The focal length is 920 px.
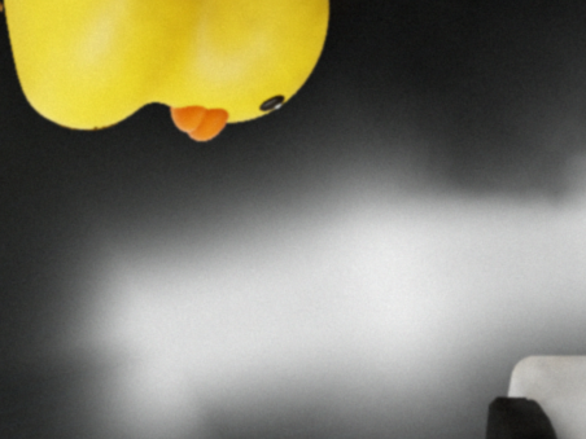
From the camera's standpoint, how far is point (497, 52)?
0.14 m

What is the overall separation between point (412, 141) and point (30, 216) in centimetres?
7.1

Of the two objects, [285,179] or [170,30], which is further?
[285,179]

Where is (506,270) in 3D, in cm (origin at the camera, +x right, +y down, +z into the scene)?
(3.9, 0.9, 16.6)

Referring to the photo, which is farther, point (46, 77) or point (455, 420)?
point (455, 420)

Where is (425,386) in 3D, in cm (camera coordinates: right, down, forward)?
(2.7, 3.3, 18.4)

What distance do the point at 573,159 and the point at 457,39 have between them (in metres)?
0.03

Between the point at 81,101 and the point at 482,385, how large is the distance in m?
0.11

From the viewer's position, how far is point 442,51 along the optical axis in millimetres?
144

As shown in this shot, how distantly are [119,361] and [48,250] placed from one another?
2.9 cm

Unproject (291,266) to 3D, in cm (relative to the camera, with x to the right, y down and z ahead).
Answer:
(0.0, 0.9, 17.0)

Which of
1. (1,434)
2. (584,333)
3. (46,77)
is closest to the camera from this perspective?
(46,77)

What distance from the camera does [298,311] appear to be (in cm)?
17.6

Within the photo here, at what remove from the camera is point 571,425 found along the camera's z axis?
0.372 ft

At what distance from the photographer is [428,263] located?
167mm

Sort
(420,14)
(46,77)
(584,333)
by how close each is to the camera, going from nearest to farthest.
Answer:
(46,77)
(420,14)
(584,333)

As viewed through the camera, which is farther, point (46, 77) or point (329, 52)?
point (329, 52)

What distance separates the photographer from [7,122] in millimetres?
160

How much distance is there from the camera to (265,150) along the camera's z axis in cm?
15.7

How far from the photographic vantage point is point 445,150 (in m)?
0.15

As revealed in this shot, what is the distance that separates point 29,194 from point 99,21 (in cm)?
7.4

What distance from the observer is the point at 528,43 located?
0.464ft

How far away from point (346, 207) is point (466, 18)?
4.0cm
